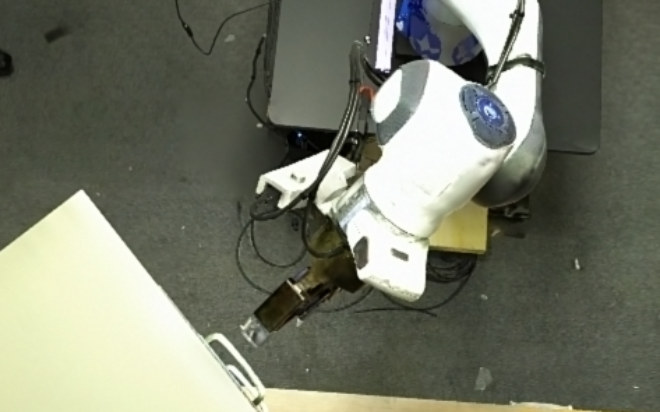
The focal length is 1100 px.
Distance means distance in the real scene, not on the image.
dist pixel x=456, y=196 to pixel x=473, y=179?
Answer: Straight line: 23 millimetres.
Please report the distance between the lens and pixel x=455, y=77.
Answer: 1067 millimetres, roughly.
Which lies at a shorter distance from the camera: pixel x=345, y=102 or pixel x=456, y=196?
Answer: That's pixel x=456, y=196.
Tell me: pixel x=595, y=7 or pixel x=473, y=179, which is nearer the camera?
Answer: Pixel x=473, y=179 is the nearer one.
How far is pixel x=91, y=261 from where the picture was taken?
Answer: Looks like 993 millimetres.
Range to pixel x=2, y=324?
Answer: About 975 millimetres.
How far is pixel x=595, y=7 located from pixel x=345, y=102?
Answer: The distance is about 506 millimetres.
